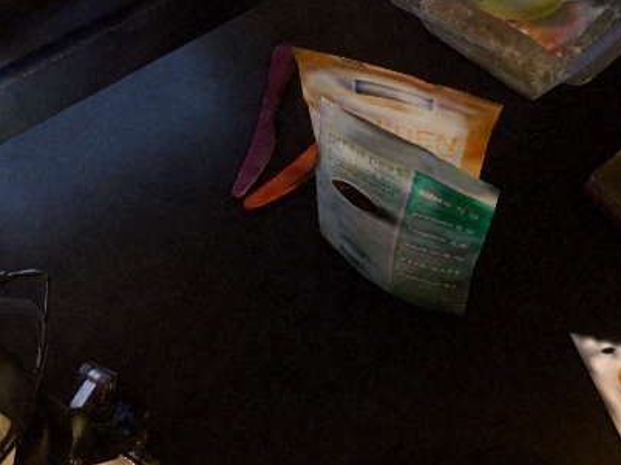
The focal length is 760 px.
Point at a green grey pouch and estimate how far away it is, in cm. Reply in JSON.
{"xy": [397, 238], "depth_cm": 53.3}
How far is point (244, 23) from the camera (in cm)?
76.2
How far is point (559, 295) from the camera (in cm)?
60.5
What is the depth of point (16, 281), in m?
0.66
